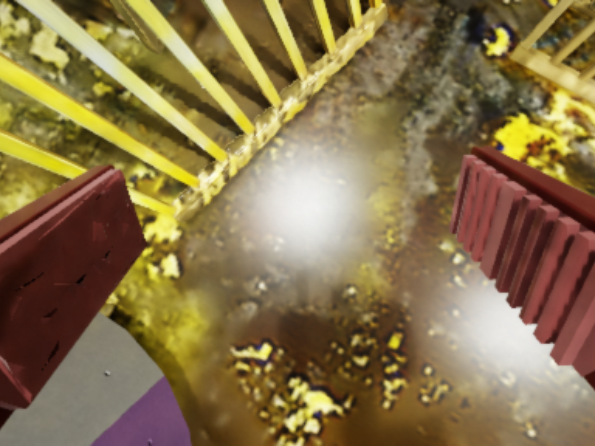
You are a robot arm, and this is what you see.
**Looking at the image, does the yellow slatted rack seen at [257, 137] sit to the right of the end effector? Reply YES or NO.**
NO

**For alignment with the spot at [90, 442], how should the TCP move sideways and vertically in the tool frame? Reply in plain English.**
19.8 centimetres left and 28.7 centimetres down in the gripper's own frame.

**Figure out the distance from the fingertips to the spot at [53, 437]. Tell me briefly.**
About 34.6 centimetres.

